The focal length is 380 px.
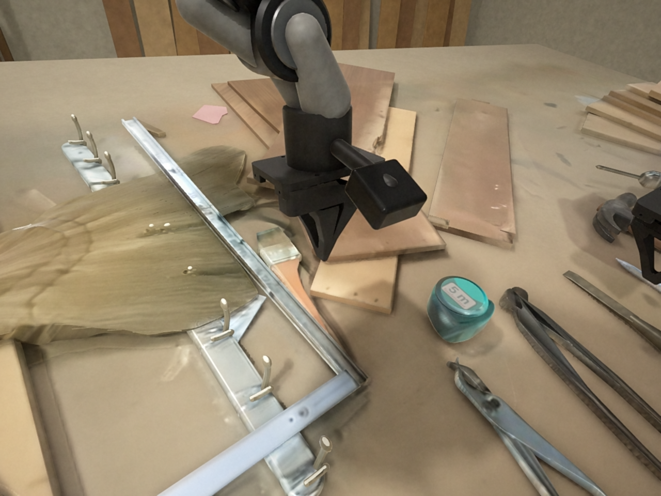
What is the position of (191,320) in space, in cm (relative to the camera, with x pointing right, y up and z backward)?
(-13.2, -6.9, -36.1)

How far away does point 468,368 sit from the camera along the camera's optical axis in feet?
1.179

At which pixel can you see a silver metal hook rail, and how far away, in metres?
(257, 408), 0.309 metres

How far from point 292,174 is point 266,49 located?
0.092 meters

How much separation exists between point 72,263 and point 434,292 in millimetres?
357

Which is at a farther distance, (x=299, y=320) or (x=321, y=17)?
(x=299, y=320)

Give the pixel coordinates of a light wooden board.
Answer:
[372,278]

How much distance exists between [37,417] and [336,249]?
0.312m

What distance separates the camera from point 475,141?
2.473 ft

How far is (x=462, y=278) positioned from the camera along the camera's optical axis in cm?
41.4

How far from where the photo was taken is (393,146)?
0.705 metres

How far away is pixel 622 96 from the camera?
3.263 ft

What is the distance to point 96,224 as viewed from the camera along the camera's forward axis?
1.345ft

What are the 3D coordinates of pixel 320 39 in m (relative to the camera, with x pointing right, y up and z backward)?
(-0.006, 0.132, -0.239)

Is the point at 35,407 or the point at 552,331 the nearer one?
the point at 35,407

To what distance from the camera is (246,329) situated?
1.235 feet

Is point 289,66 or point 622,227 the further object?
point 622,227

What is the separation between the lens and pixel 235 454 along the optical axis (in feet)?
0.880
